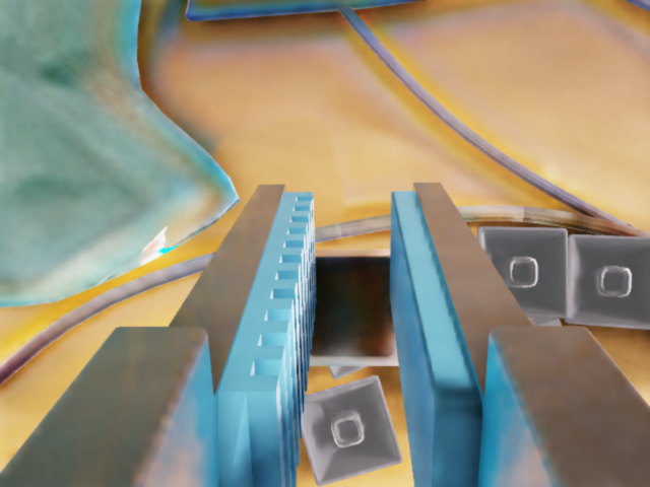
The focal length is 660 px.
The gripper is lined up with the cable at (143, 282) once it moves 4cm left and 3cm down.
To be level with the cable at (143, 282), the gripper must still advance 4cm.
